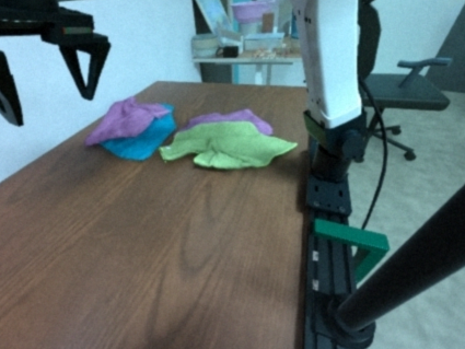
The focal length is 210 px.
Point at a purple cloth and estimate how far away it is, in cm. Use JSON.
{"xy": [126, 114], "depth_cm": 70.8}
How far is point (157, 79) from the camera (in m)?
1.068
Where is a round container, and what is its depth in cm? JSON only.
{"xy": [209, 46], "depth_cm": 128.1}
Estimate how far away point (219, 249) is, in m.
0.345
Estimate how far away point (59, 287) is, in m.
0.321
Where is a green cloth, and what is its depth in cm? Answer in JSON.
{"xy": [230, 153], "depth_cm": 49.9}
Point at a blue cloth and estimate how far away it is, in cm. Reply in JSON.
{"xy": [138, 150], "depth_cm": 57.9}
